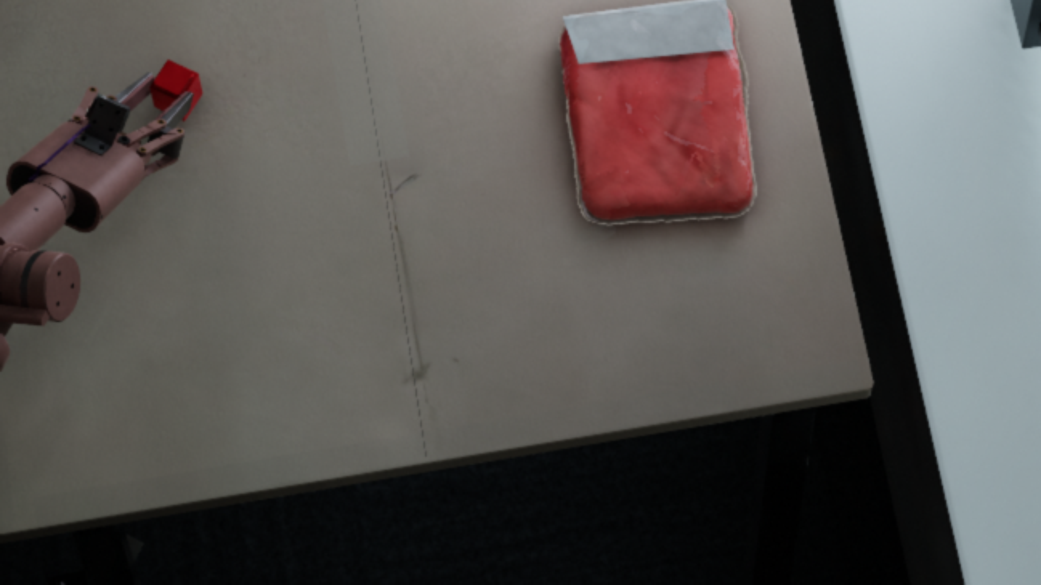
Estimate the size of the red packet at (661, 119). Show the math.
Physical size ~ 15.9 cm
Endpoints: (569, 128), (747, 111)
Size in pixels = sqrt((747 - 569)**2 + (128 - 111)**2) = 179 px
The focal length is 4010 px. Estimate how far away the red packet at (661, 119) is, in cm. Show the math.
Depth = focal length * physical size / size in pixels = 4010 * 15.9 / 179 = 356.2 cm
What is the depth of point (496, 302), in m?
3.528
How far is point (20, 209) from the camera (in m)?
3.316
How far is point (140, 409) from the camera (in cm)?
346.4
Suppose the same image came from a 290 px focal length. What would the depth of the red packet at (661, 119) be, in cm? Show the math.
Depth = focal length * physical size / size in pixels = 290 * 15.9 / 179 = 25.8 cm
